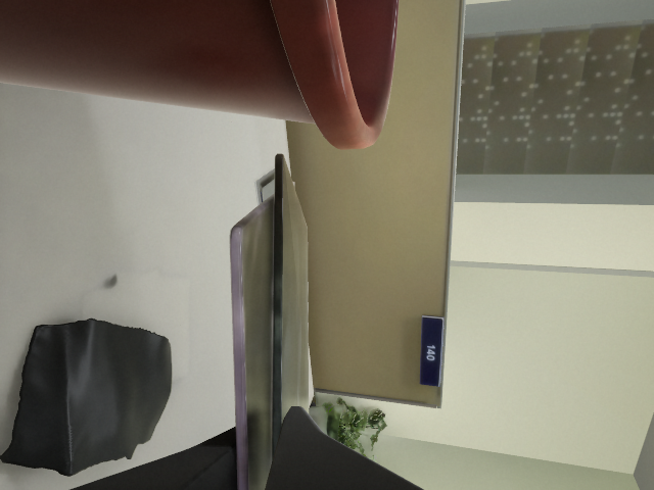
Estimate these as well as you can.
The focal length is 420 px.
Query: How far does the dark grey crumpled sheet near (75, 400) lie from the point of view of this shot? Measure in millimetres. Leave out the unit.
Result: 365
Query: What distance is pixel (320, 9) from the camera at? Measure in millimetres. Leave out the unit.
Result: 123
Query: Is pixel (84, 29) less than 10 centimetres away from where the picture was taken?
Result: No.
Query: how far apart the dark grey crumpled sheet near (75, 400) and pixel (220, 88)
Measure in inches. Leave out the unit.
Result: 12.6
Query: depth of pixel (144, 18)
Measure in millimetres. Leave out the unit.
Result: 158
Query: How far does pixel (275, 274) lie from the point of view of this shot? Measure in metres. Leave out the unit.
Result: 0.104
